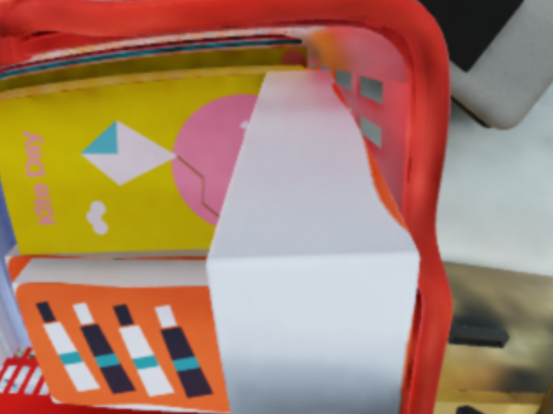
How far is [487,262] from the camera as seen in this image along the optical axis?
3.354 feet

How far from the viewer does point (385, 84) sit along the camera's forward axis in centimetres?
17.4

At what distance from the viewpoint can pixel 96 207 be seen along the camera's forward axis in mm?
309

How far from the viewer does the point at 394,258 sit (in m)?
0.08

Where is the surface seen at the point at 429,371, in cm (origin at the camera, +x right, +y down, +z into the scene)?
(6.3, 6.7, 19.1)

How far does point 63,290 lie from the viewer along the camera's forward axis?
30.3cm

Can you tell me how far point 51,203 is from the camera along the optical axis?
30.9 centimetres

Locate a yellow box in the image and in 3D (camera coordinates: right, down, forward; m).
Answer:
[118,64], at (-0.106, -0.096, 0.316)

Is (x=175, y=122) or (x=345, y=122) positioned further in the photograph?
(x=175, y=122)

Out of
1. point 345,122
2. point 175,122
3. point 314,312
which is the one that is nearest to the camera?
point 314,312

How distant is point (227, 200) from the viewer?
0.10 m

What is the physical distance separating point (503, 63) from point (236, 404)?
2.375 feet

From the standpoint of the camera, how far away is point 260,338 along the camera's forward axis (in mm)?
86

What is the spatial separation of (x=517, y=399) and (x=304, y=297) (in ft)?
2.30

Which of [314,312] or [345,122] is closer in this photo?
[314,312]

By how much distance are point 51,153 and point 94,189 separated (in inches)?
1.46

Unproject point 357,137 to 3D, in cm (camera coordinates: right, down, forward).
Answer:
(2.3, -2.0, 14.2)

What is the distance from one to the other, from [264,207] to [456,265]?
98.4 centimetres
